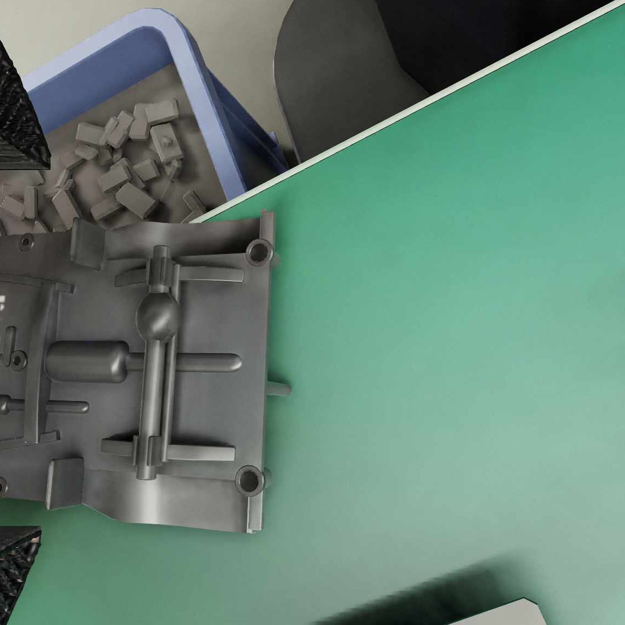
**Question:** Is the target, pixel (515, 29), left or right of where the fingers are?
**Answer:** right

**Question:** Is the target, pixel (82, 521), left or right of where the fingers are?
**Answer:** right

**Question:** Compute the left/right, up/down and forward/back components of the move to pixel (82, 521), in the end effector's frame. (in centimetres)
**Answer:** right: 1.5 cm, down: 5.0 cm, forward: 0.8 cm

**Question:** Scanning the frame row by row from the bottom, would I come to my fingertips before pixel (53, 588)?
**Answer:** no

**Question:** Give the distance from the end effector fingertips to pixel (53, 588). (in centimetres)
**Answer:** 7.0 cm

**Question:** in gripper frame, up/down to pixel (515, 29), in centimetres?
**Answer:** up: 15.8 cm

